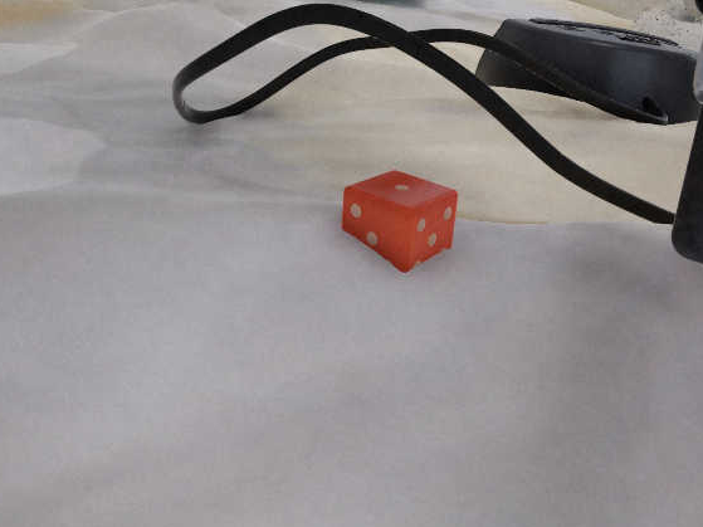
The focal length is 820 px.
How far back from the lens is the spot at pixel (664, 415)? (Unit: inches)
4.8 inches
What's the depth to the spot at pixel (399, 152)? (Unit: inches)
10.3 inches
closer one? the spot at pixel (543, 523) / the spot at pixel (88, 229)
the spot at pixel (543, 523)
